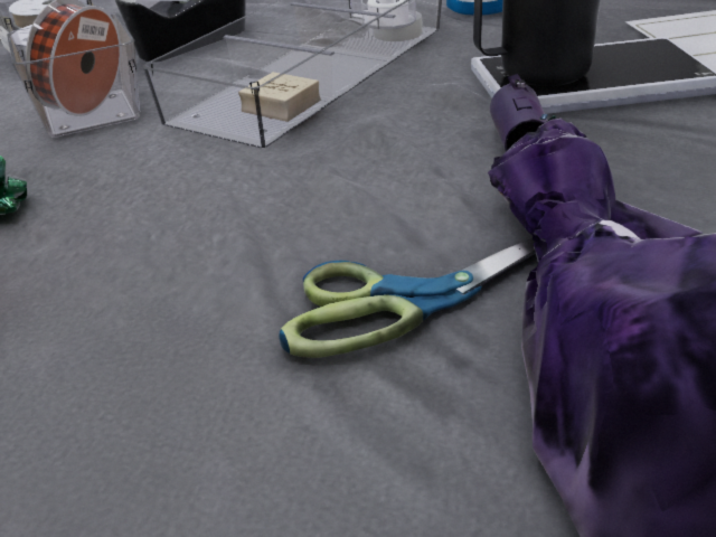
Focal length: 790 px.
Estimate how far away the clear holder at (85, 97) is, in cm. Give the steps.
True size ~ 9.4 cm
Edges: (23, 86), (136, 62)
Size in the image = sqrt((136 - 23)**2 + (86 - 62)**2) = 116 px
Depth = focal length * true size / size in the image = 790 * 9.4 / 116 = 64.0 cm
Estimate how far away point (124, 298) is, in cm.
49.3
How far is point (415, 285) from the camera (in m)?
0.47
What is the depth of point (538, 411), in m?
0.36
